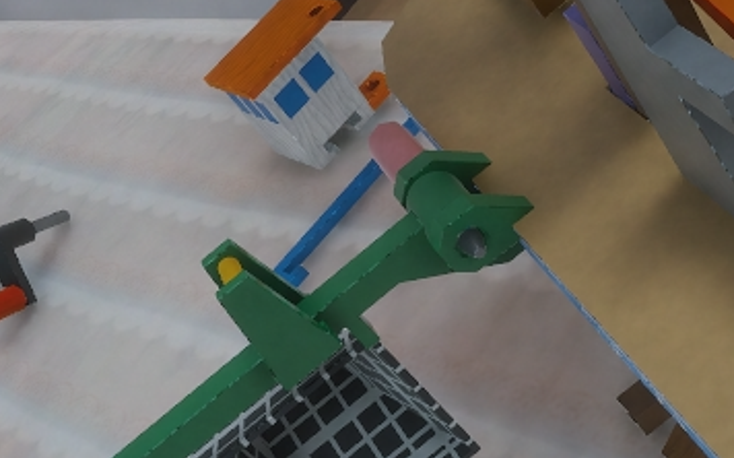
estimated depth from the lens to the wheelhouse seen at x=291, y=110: 0.675m
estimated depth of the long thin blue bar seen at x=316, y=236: 0.643m
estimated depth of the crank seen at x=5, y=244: 0.775m
